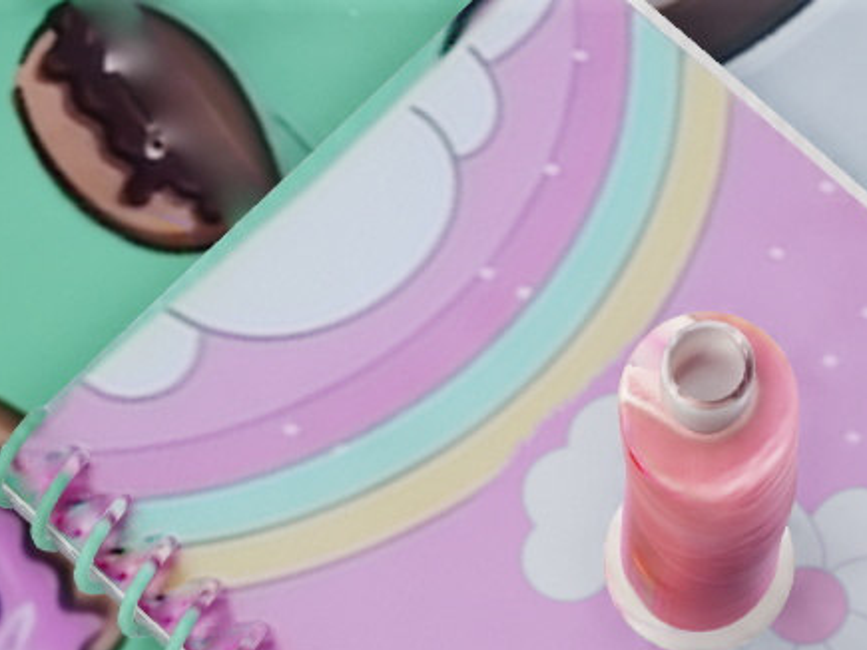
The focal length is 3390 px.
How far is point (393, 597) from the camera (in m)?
0.42
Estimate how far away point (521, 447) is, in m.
0.43
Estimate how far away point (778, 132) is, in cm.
44.3
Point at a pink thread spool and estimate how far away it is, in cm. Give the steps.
Position in the image: (668, 545)
Opposite edges: (626, 481), (797, 486)
Size in pixels = √((797 − 626)² + (486 − 481)²) = 171 px
Real size ≈ 1.9 cm
Distance = focal length × real size / size in pixels = 3390 × 1.9 / 171 = 37.7 cm
